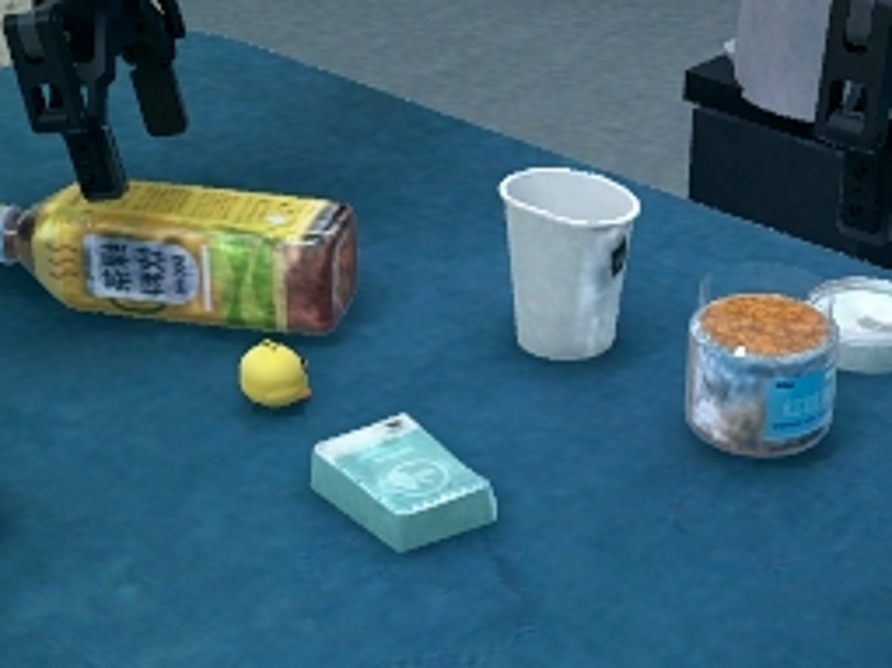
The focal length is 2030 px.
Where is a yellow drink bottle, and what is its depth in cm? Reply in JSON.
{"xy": [110, 271], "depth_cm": 105.0}
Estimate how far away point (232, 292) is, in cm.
104.7
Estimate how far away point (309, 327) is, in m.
1.052
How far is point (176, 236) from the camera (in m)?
1.038
